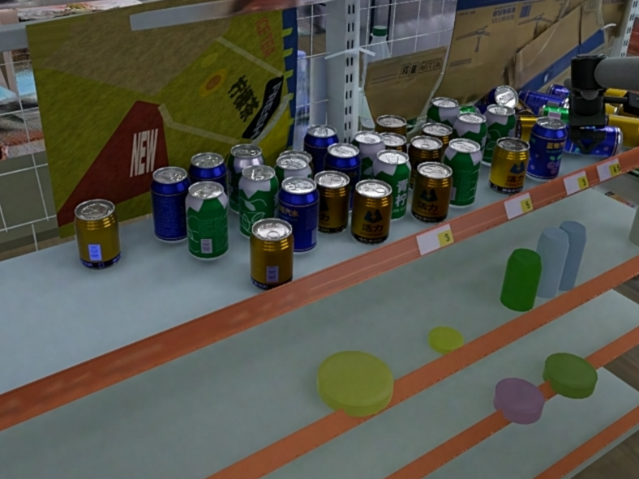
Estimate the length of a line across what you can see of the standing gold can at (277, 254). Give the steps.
True size ≈ 6.4 cm
Edges: (249, 254), (293, 254)
Apparent size = 293 - 249 = 44 px
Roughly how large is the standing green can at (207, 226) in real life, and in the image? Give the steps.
True size ≈ 12.4 cm
Edges: (206, 181), (208, 259)
Apparent size = sqrt((208 - 206)^2 + (259 - 181)^2) = 78 px
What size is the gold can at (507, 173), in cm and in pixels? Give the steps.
True size ≈ 11.0 cm
Edges: (504, 194), (514, 137)
Apparent size = sqrt((514 - 504)^2 + (194 - 137)^2) = 58 px
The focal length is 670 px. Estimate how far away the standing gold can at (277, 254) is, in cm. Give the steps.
Distance = focal length * true size / apparent size = 670 * 6.4 / 44 = 97.5 cm
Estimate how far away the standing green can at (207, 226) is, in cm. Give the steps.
Distance = focal length * true size / apparent size = 670 * 12.4 / 78 = 106.5 cm
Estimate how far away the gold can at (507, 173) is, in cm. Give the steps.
Distance = focal length * true size / apparent size = 670 * 11.0 / 58 = 127.1 cm
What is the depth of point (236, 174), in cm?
115.5
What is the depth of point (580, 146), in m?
1.388
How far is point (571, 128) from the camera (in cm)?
134.9
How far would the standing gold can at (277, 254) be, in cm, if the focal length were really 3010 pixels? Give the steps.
Distance = focal length * true size / apparent size = 3010 * 6.4 / 44 = 437.8 cm
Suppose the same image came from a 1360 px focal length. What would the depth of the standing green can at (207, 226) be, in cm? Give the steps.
Distance = focal length * true size / apparent size = 1360 * 12.4 / 78 = 216.2 cm
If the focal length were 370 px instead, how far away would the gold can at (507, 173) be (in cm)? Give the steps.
Distance = focal length * true size / apparent size = 370 * 11.0 / 58 = 70.2 cm
